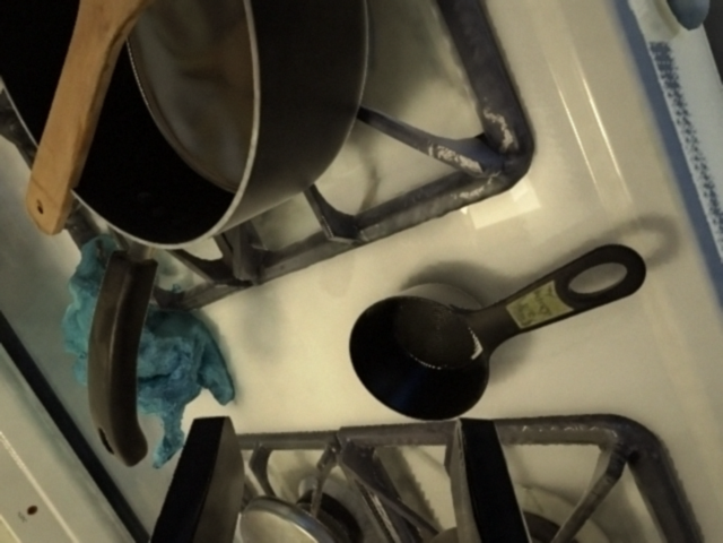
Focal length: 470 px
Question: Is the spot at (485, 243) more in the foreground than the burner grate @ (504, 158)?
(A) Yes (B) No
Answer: B

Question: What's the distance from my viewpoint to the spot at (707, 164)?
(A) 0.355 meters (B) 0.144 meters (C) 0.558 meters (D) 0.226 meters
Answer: D

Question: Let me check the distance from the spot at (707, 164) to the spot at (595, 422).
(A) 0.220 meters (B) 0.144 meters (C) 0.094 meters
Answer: B

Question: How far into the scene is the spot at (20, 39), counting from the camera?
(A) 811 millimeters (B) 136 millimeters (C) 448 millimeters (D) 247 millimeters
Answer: D

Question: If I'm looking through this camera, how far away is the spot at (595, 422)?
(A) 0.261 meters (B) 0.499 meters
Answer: A

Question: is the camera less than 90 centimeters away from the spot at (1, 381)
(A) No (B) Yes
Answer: B

